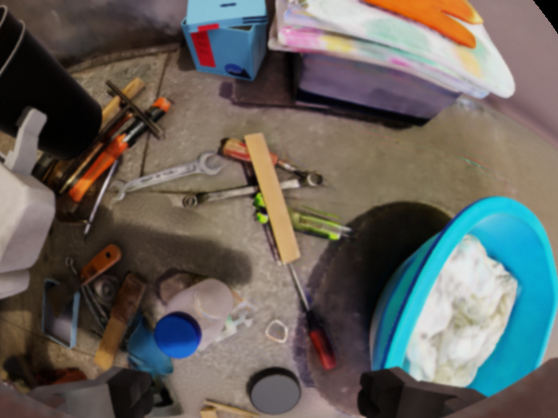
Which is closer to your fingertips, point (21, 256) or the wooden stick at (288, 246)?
Point (21, 256).

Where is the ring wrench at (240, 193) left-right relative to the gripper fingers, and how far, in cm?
Left 2.5 centimetres.

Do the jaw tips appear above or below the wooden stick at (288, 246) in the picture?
Below.

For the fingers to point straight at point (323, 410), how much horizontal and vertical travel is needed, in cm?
Right 11.5 centimetres, then down 22.2 centimetres.

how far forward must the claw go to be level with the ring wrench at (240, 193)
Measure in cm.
28.1 centimetres.

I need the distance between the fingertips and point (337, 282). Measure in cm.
31.9 centimetres.

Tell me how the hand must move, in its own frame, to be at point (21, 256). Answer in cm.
Left 16.6 centimetres, then up 4.7 centimetres, then forward 4.0 centimetres.

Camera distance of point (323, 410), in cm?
35.8 centimetres.

